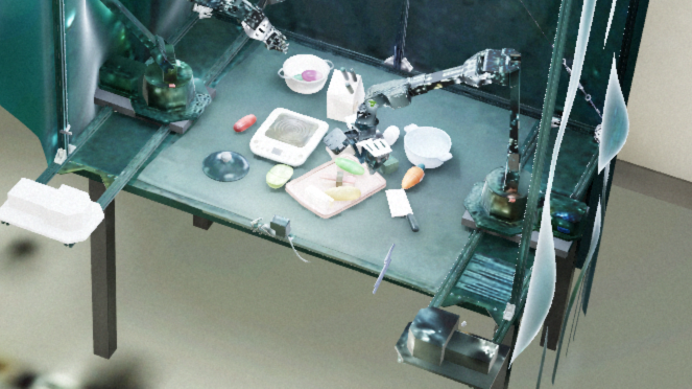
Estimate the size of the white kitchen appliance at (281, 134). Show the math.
Real size ≈ 16.0 cm
Edge pixels: (258, 127), (316, 146)
Apparent size = sqrt((316 - 258)^2 + (146 - 127)^2) = 61 px
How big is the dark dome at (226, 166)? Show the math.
Real size ≈ 11.6 cm
Edge pixels: (202, 166), (249, 166)
Apparent size = 249 - 202 = 47 px
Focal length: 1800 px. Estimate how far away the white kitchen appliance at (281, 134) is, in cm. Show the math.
Distance from the camera = focal length * real size / apparent size = 1800 * 16.0 / 61 = 472.1 cm
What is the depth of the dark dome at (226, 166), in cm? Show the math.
Distance from the camera = focal length * real size / apparent size = 1800 * 11.6 / 47 = 444.3 cm
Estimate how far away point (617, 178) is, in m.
5.78
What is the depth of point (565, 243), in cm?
435.8
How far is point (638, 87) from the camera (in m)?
5.56
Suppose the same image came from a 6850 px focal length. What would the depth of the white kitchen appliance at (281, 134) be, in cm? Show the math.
Distance from the camera = focal length * real size / apparent size = 6850 * 16.0 / 61 = 1796.7 cm
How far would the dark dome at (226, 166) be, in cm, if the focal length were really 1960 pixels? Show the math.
Distance from the camera = focal length * real size / apparent size = 1960 * 11.6 / 47 = 483.7 cm
